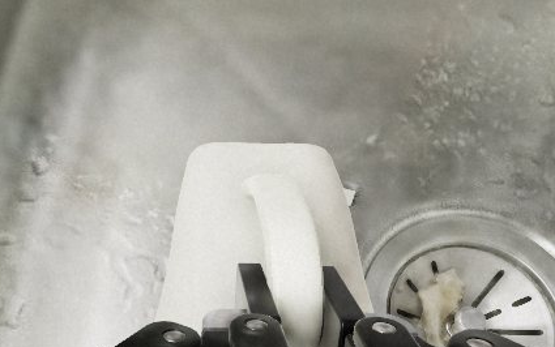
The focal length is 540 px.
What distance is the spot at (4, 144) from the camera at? 278 mm
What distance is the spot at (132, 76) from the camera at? 330 mm
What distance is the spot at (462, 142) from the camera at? 336 mm
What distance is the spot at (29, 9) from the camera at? 315 mm
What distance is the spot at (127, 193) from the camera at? 292 mm
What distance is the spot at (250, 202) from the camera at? 208 mm
